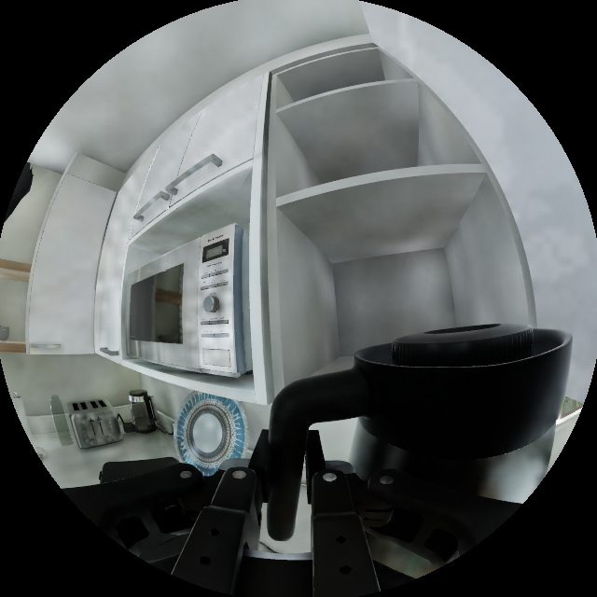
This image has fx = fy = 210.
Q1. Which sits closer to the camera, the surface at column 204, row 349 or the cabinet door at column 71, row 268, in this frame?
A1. surface at column 204, row 349

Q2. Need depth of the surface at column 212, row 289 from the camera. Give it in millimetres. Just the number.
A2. 340

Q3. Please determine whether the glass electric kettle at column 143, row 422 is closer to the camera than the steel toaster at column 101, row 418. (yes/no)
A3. no

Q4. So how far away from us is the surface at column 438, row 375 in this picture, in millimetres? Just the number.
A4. 51

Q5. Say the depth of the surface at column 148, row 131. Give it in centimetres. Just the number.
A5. 62.7

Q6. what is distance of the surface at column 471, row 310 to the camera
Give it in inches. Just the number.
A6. 14.0

